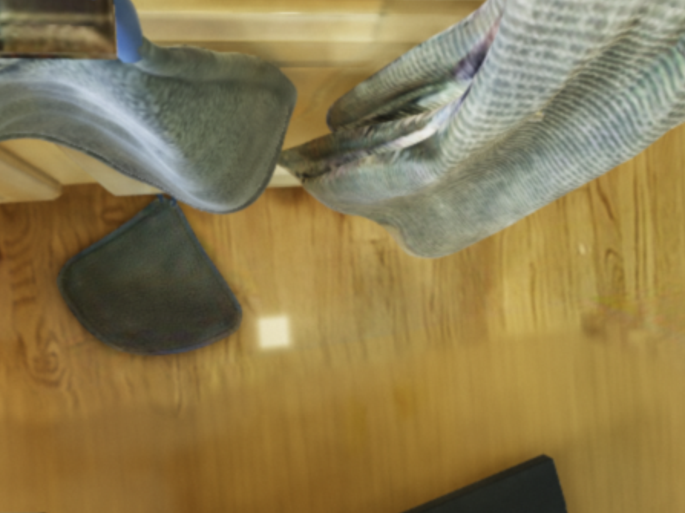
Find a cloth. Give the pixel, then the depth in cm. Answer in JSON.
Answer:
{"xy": [213, 150], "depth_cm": 28.0}

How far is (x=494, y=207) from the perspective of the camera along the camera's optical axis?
359mm

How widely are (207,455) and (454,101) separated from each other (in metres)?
0.807

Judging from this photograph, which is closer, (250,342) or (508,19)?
(508,19)

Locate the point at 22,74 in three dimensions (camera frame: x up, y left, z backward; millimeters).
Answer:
(56, 99, -214)

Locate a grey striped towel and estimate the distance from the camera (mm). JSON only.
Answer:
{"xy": [632, 22], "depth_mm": 186}

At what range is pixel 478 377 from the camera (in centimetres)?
103.2

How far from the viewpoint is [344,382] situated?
0.986 m

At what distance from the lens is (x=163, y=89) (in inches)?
8.12

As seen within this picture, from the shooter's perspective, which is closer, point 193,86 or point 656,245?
point 193,86

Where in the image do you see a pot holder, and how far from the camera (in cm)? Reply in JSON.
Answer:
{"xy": [178, 284], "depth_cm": 92.6}

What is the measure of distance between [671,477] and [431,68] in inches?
42.95

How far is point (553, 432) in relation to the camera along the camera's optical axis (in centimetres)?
105.8

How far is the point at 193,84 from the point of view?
0.222 meters

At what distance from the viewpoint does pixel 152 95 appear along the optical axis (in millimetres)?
206

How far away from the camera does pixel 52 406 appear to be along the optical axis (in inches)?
35.53

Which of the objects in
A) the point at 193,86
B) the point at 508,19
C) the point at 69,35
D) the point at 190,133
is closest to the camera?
the point at 69,35

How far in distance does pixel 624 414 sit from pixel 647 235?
0.304 meters

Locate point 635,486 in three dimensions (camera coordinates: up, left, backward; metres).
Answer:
(-0.390, -0.496, -1.090)

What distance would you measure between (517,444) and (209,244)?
574 millimetres
